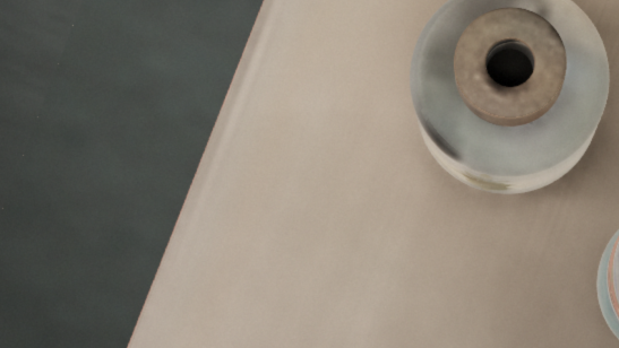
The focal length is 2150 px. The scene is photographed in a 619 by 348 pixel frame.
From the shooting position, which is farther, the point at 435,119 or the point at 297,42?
the point at 297,42

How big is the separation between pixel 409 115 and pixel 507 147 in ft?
0.307

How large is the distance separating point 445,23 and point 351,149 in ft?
0.319

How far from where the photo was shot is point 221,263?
831 millimetres

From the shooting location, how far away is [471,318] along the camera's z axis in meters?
0.821

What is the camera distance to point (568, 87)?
0.742 metres

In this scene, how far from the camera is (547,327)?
2.684ft

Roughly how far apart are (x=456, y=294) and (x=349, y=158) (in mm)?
67

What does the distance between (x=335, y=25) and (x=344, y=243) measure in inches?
3.35

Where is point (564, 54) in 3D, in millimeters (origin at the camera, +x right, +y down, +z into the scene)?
(85, -40, 719)

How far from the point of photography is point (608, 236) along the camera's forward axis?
2.689ft

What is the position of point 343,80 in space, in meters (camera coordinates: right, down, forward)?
(0.013, -0.036, 0.834)

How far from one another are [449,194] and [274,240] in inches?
2.74

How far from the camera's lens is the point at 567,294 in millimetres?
819

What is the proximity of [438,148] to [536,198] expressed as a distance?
0.256ft

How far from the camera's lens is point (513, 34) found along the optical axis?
721 millimetres

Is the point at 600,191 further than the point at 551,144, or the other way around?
the point at 600,191

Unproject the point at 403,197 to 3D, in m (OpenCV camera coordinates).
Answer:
(0.036, 0.009, 0.827)

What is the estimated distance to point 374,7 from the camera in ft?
2.742

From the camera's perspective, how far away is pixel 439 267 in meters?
0.824

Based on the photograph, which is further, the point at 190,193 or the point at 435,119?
the point at 190,193
